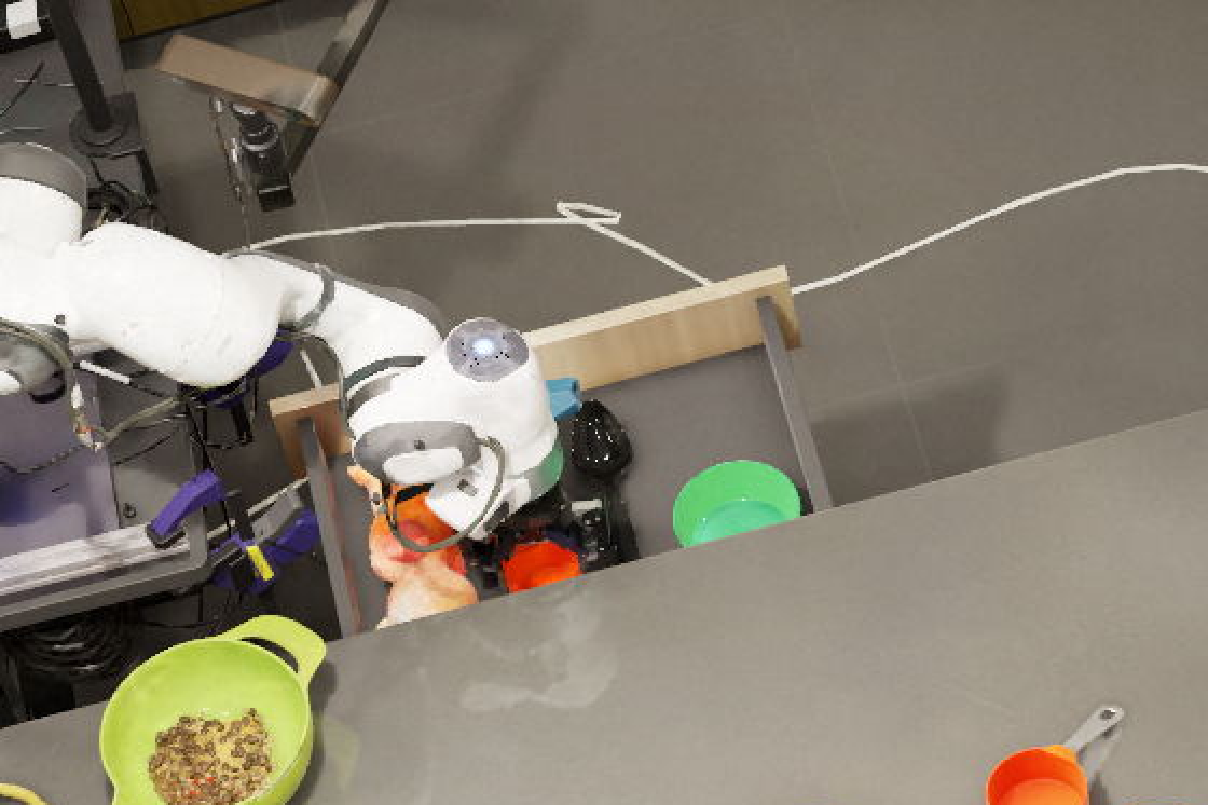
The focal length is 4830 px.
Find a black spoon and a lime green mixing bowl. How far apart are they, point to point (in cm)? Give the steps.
Black spoon: pixel (596, 458), depth ≈ 460.2 cm
Lime green mixing bowl: pixel (141, 706), depth ≈ 429.1 cm
Difference in the image plane ≈ 45.4 cm
Depth difference = 460.2 - 429.1 = 31.1 cm
Straight-line distance = sqrt(difference in the image plane^2 + depth difference^2) = sqrt(45.4^2 + 31.1^2) = 55.0 cm
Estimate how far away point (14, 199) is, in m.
4.05
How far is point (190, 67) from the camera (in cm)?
423.8
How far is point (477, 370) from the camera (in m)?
4.20
